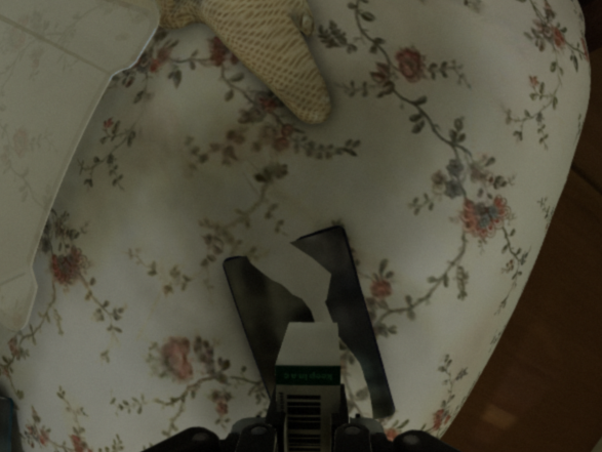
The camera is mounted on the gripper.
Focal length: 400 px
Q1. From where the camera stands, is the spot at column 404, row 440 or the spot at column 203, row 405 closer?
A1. spot at column 404, row 440

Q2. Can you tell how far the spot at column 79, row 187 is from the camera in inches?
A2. 11.0

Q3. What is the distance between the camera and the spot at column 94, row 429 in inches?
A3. 11.0

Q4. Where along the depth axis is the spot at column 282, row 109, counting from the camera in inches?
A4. 10.4

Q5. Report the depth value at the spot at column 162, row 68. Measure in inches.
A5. 10.8

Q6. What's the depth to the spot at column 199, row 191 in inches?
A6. 10.4

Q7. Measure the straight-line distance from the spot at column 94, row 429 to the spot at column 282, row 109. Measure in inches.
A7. 12.0

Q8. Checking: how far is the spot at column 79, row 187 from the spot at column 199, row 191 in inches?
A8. 4.2

